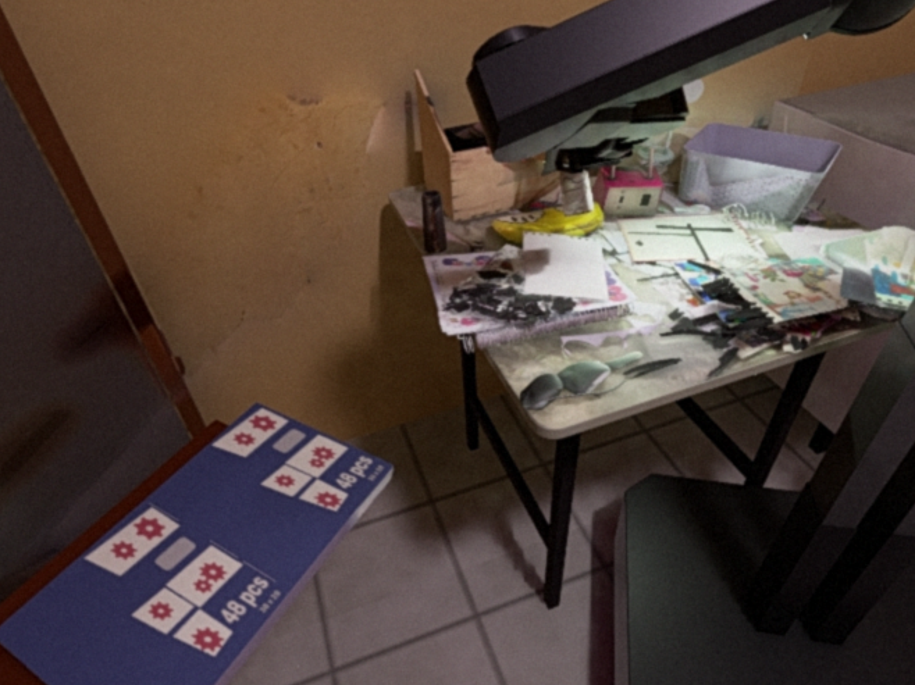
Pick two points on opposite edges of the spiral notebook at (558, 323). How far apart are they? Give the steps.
True size ~ 24.0 cm
Endpoints: (477, 341), (627, 309)
Size in the image = sqrt((627 - 477)**2 + (341 - 309)**2) = 153 px
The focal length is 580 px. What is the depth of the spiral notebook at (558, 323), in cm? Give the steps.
Depth = focal length * true size / size in the image = 580 * 24.0 / 153 = 91.0 cm
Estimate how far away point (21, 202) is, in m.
1.12
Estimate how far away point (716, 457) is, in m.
1.69
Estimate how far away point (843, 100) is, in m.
1.44
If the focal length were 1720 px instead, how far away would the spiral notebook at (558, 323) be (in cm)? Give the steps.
Depth = focal length * true size / size in the image = 1720 * 24.0 / 153 = 269.8 cm
